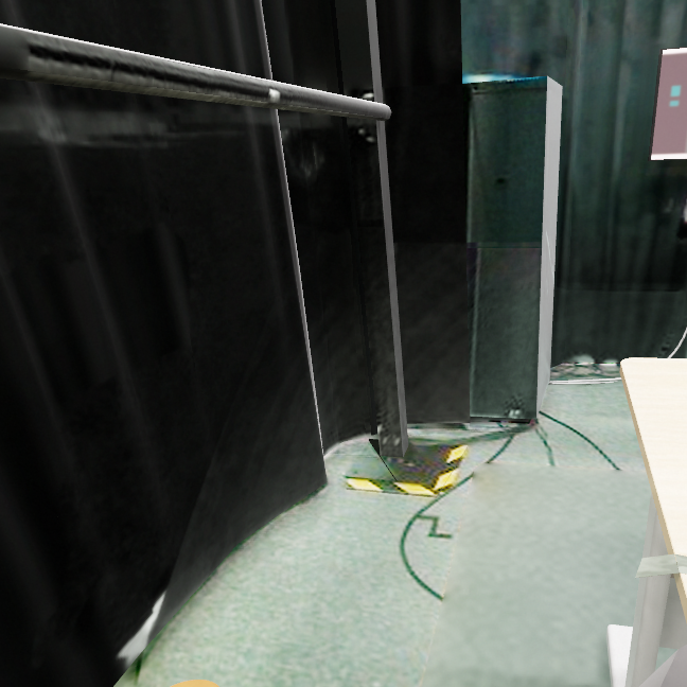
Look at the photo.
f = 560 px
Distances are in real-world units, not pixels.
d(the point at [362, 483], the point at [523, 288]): 0.80 meters
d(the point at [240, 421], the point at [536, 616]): 0.84 meters
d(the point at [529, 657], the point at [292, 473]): 0.80 meters
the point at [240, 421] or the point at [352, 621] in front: the point at [352, 621]
